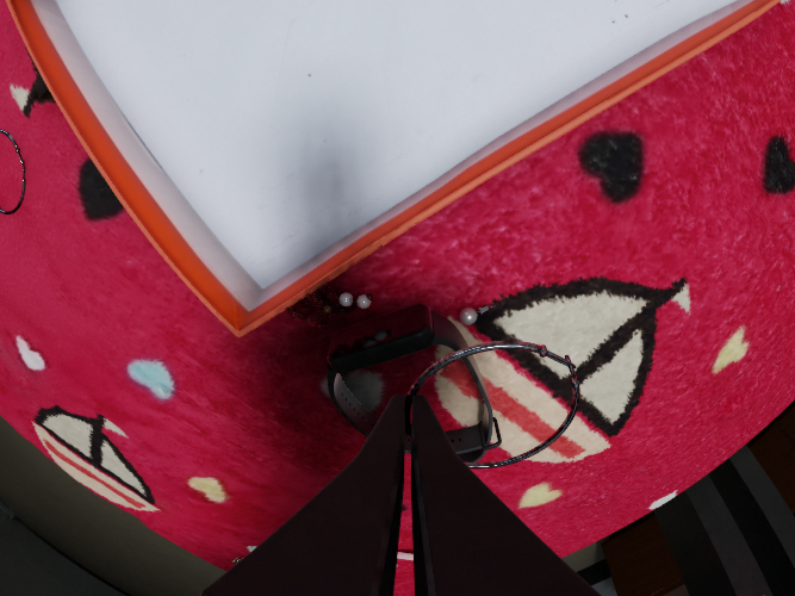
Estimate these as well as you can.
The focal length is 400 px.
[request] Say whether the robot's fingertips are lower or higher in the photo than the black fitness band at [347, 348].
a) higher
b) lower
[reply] b
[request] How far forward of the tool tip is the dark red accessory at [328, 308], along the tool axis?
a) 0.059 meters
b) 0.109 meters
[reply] a
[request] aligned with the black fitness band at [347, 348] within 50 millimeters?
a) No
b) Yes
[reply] b
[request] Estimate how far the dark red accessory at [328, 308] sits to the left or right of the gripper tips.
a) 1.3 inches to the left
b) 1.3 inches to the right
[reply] a
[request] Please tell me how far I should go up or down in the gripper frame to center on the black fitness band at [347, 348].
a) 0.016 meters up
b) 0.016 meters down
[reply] b
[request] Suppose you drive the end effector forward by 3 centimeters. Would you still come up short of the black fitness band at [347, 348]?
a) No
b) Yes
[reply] b
